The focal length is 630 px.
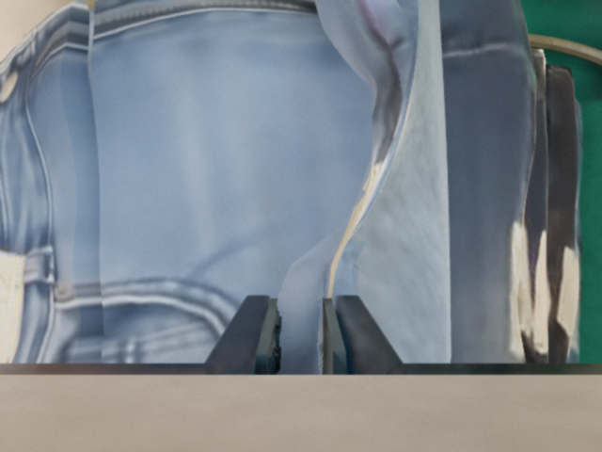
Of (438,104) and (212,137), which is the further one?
(212,137)

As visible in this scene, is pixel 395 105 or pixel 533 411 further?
pixel 395 105

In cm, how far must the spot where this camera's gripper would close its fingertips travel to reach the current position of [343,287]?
1.9

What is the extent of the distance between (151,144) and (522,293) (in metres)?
0.230

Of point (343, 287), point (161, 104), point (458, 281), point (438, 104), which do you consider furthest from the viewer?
point (458, 281)

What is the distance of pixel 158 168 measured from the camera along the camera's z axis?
230 mm

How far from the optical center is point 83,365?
60 millimetres

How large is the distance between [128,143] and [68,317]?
7.1 cm

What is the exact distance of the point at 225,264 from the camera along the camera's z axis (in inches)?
9.02

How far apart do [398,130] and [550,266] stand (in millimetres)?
277

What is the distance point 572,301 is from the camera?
39.3cm

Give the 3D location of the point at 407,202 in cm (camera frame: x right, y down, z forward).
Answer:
(3.1, -0.7, 18.1)

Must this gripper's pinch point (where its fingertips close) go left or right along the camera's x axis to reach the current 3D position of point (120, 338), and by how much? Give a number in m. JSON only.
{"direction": "left", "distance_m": 0.066}

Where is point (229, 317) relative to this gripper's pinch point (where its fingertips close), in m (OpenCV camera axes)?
(-0.026, 0.007, 0.075)

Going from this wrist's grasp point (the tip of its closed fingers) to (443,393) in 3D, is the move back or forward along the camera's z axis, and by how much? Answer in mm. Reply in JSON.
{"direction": "back", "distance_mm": 111}

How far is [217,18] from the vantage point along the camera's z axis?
0.235m

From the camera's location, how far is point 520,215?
32.0 centimetres

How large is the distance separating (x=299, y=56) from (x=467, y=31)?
126mm

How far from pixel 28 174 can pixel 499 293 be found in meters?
0.221

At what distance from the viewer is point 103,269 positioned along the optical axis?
0.231 metres

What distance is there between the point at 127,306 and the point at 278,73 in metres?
0.103

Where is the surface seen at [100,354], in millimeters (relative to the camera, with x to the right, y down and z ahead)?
(-77, 49, 243)

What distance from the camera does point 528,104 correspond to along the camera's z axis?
32.7 centimetres

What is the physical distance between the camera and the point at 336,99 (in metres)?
0.243

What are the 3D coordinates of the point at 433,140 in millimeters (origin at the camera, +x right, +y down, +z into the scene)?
(41, -26, 195)

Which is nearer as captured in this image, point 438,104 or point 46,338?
point 438,104

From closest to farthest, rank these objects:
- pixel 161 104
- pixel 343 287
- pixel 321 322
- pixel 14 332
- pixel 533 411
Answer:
pixel 533 411, pixel 321 322, pixel 343 287, pixel 161 104, pixel 14 332
